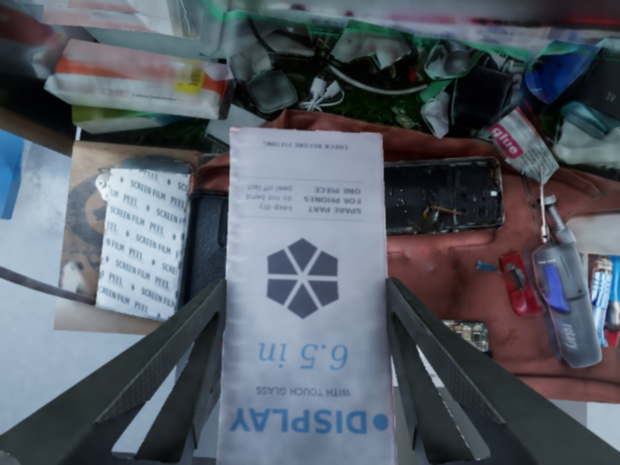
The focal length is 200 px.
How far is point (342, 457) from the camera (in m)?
0.092
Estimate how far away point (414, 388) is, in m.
0.078
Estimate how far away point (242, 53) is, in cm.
21.3
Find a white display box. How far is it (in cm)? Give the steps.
Position in the image: (316, 211)
Opposite edges: (226, 295), (386, 295)
Span in pixels = 386 − 226 = 160 px
True span ≈ 7.9 cm
Depth = focal length × true span ÷ span in pixels = 200 × 7.9 ÷ 160 = 9.9 cm
